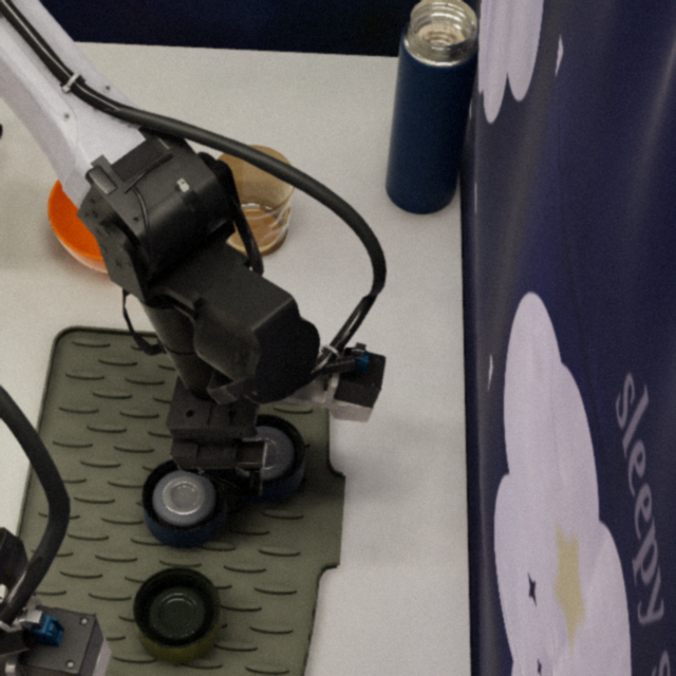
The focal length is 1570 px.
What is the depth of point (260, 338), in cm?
95.2
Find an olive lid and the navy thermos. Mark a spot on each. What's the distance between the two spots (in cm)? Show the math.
Olive lid: pixel (177, 614), depth ≈ 116.8 cm
Navy thermos: pixel (437, 85), depth ≈ 126.8 cm
Difference in the image plane ≈ 45.5 cm
Depth difference = 126.8 − 116.8 = 10.0 cm
Straight-line distance = √(difference in the image plane² + depth difference²) = √(45.5² + 10.0²) = 46.6 cm
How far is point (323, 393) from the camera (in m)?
1.08
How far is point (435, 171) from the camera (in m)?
1.36
